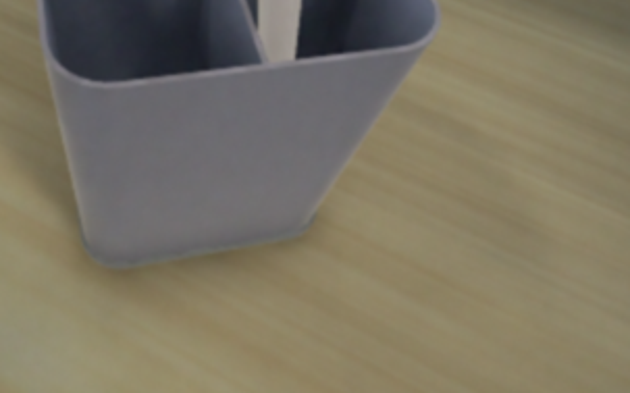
Prompt: So how far away from us is the point at [121, 69] in this picture?
1: 25 centimeters
2: 15 centimeters
Response: 2

Prompt: When you look at this photo, can you tell me which of the two, the point at [298, 200] or the point at [215, 136], is positioned farther away from the camera that took it?
1: the point at [298, 200]
2: the point at [215, 136]
Response: 1

Prompt: If you measured straight from the point at [107, 94] to the point at [298, 200] with a ruler, what would you get?
1: 9 centimeters
2: 14 centimeters
3: 3 centimeters
4: 5 centimeters
Response: 1

Prompt: The point at [190, 208] and the point at [107, 94]: which one is nearer to the camera?
1: the point at [190, 208]
2: the point at [107, 94]
Response: 2

Prompt: Range to the point at [175, 192]?
1: 23 centimeters
2: 8 centimeters
3: 14 centimeters
4: 5 centimeters
Response: 3

Prompt: Between the point at [121, 69] and the point at [215, 136], what's the distance?
1: 3 centimeters
2: 5 centimeters
Response: 2

Prompt: How much distance separates the camera from the point at [154, 5]?
1: 22 centimeters
2: 7 centimeters
3: 4 centimeters
4: 13 centimeters
Response: 4

